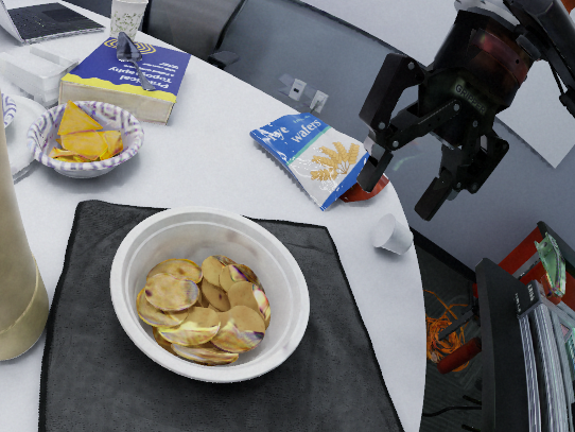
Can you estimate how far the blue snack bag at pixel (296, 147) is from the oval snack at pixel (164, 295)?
around 33.0 centimetres
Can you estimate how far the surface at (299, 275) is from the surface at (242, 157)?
around 26.1 centimetres
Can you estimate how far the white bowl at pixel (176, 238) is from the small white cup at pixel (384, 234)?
around 28.0 centimetres
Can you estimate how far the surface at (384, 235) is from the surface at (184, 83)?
around 47.0 centimetres
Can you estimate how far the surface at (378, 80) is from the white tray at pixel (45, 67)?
around 54.2 centimetres
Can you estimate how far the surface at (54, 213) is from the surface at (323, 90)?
around 161.1 centimetres
